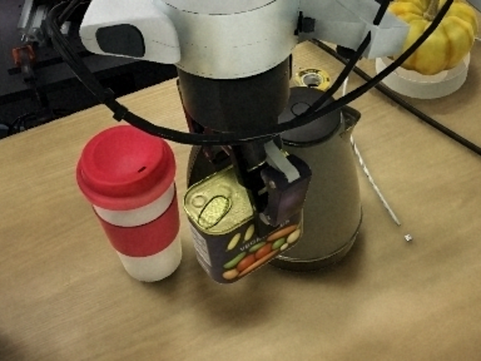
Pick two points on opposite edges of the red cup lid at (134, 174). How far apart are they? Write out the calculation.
Real size ≈ 9.0 cm
Opposite edges: (81, 151), (167, 188)
Apparent size = sqrt((167 - 81)^2 + (188 - 151)^2) = 94 px
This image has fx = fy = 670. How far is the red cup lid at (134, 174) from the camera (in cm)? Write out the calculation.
Depth = focal length * real size / apparent size = 670 * 9.0 / 94 = 64.1 cm
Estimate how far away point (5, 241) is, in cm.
79.3
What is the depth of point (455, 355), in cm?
68.2
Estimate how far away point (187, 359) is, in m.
0.69
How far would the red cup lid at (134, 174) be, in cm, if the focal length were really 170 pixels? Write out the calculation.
Depth = focal length * real size / apparent size = 170 * 9.0 / 94 = 16.3 cm
